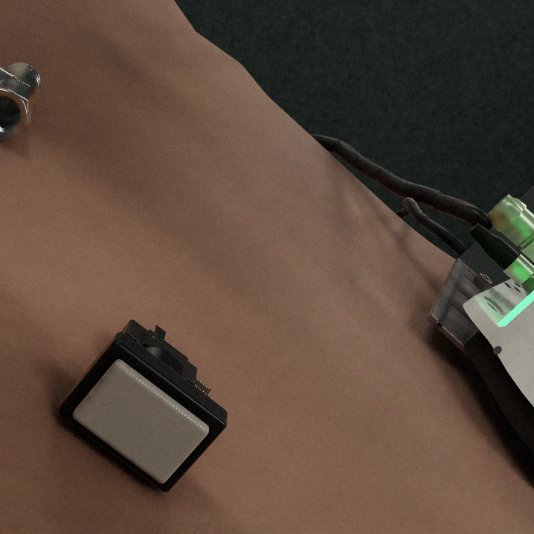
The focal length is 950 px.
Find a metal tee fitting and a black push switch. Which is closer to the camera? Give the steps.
Metal tee fitting: pixel (13, 108), depth ~ 45.8 cm
Black push switch: pixel (126, 380), depth ~ 30.7 cm
Depths: 30.7 < 45.8
Closer to the camera: black push switch
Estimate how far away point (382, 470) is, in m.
0.434
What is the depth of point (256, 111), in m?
0.758
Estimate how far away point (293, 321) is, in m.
0.497
